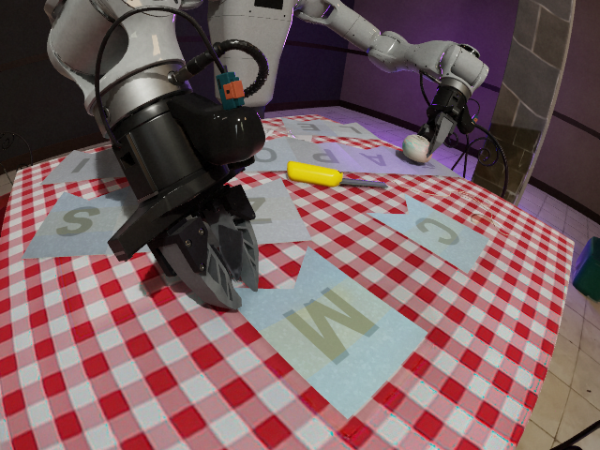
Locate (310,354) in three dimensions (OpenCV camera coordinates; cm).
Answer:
(0.8, 9.8, 21.6)

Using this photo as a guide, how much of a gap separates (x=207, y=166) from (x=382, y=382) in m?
0.199

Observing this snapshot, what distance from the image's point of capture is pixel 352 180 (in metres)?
0.477

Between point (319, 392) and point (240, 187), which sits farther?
point (240, 187)

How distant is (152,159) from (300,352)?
0.172 m

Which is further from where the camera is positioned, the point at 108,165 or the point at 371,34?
the point at 371,34

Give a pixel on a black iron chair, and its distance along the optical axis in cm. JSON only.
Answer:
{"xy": [498, 145], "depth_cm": 74.4}

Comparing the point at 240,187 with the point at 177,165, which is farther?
the point at 240,187

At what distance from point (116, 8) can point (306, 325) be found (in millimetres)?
268

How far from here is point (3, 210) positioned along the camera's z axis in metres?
0.745

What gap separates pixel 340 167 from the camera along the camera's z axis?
52.5 cm

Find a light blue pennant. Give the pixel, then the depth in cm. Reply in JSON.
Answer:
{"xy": [446, 231], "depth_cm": 39.2}

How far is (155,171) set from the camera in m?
0.177

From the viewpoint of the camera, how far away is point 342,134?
0.712 m

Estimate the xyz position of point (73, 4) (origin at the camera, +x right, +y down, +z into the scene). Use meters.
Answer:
(-0.151, -0.147, 0.125)

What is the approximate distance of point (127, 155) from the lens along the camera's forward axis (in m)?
0.181

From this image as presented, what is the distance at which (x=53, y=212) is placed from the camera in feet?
1.050

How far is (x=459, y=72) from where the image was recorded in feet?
1.841

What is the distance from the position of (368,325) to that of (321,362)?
0.188 feet
